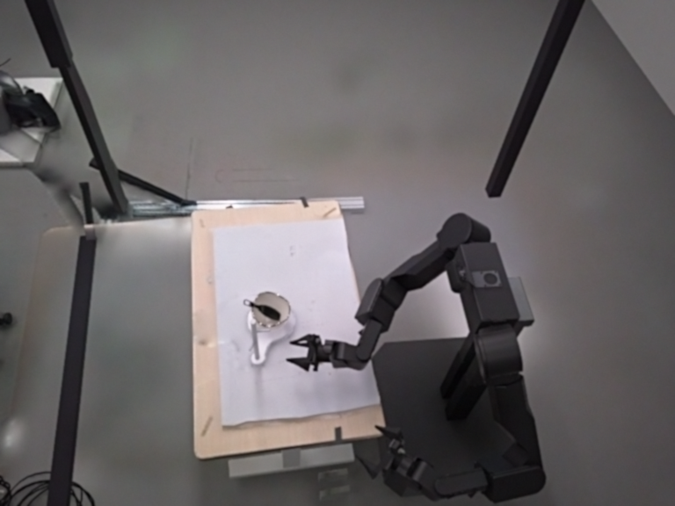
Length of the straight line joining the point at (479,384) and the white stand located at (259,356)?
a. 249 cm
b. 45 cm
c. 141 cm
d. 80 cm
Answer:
d
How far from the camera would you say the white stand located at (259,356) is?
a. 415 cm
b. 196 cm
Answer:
b
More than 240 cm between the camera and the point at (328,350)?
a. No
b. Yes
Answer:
a
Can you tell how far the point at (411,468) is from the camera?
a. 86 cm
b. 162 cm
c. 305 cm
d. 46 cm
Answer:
b
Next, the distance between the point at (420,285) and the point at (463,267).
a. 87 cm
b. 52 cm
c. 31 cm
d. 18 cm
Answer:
c
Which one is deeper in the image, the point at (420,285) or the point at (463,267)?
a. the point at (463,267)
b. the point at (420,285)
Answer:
b
